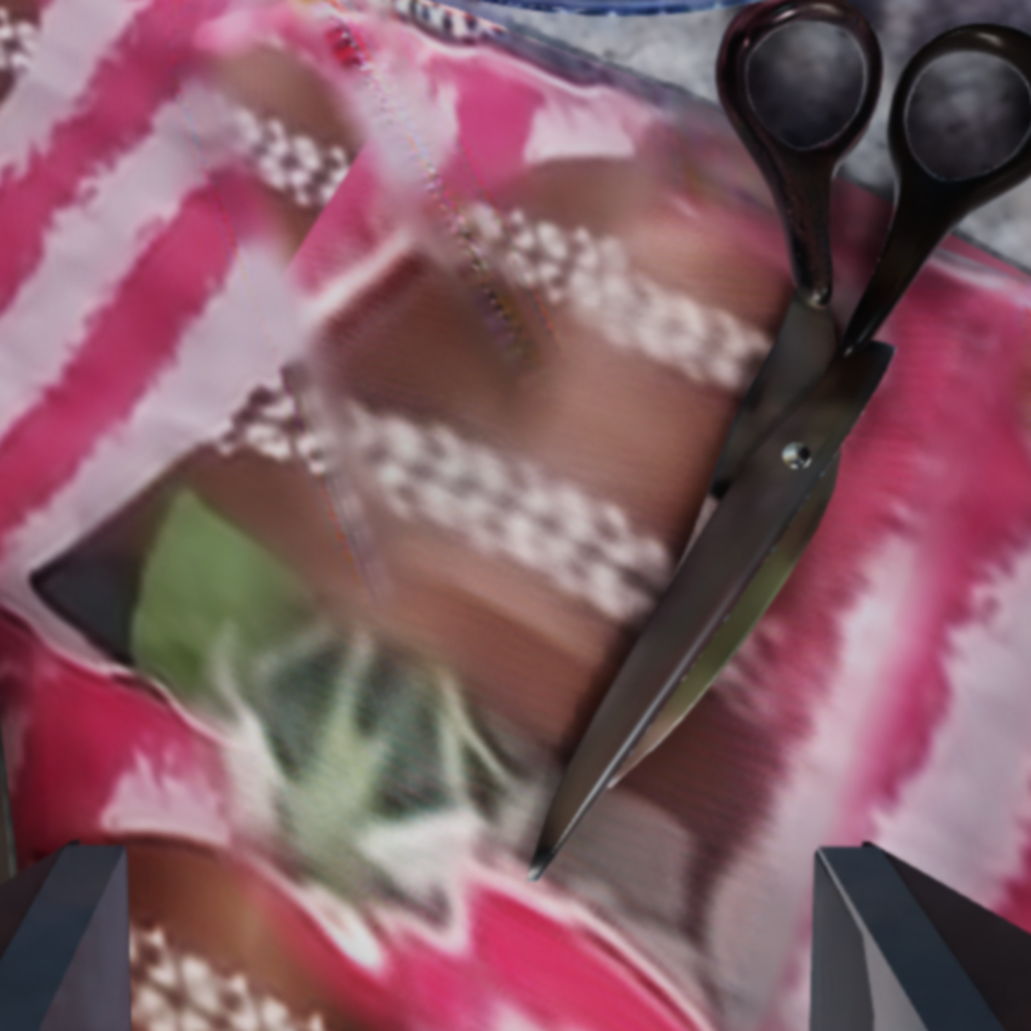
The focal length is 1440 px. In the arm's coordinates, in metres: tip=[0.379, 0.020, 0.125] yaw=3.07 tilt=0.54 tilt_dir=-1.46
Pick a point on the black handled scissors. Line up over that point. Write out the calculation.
Black handled scissors: pixel (793, 454)
Spot straight below the gripper: (518, 961)
Error right in the picture ≈ 0.051 m
Error up in the picture ≈ 0.083 m
Picture right, in the arm's axes = (cos(yaw), sin(yaw)) = (cos(3.07), sin(3.07)) = (-0.997, 0.072)
Picture up, in the arm's axes = (-sin(yaw), cos(yaw)) = (-0.072, -0.997)
Move = error right × picture right + error up × picture up = 0.051 × (-0.997, 0.072) + 0.083 × (-0.072, -0.997) = (-0.057, -0.079) m
New position = tip + move = (0.379, 0.020) + (-0.057, -0.079) = (0.322, -0.059) m
Length of the move = √((-0.057)² + (-0.079)²) = 0.097 m
Lined up already (within 0.02 m)? 0.097 ≥ 0.02, so no
